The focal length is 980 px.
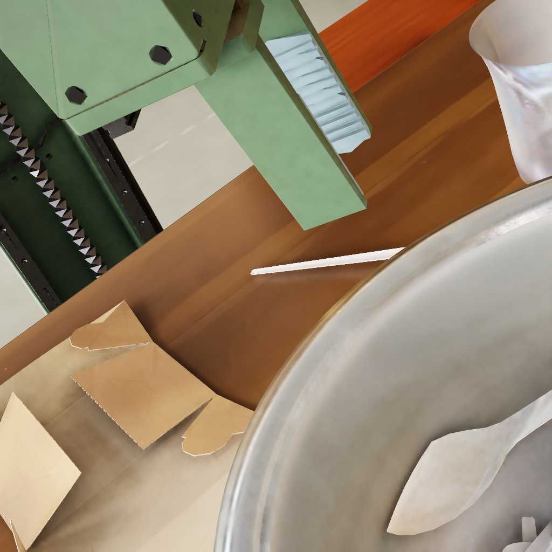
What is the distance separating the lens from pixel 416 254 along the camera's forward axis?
1.219 feet

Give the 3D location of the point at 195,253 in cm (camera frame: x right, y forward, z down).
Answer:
(-5.4, 65.4, -1.5)

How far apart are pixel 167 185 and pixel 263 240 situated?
1633mm

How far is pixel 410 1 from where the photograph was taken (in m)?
1.238

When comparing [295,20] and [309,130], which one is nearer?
[309,130]

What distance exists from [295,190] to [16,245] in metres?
0.668

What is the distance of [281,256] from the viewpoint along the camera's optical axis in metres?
0.615

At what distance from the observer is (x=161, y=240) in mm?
680

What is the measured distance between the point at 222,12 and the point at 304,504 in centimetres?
16.6

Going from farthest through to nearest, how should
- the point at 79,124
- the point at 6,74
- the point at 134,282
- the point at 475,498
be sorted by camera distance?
the point at 6,74
the point at 134,282
the point at 475,498
the point at 79,124

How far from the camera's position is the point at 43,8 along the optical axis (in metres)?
0.222

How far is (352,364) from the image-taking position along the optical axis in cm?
35.6

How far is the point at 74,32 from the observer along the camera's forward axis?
0.226 meters

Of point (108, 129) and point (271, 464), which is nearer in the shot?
point (108, 129)

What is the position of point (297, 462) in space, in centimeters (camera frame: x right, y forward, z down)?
(0.7, 33.0, 6.3)

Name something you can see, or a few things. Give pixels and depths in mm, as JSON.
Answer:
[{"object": "white plastic spoon", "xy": [352, 257], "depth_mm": 582}]

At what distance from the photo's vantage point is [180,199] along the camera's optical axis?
217.1cm

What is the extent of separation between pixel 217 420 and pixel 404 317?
0.584 feet
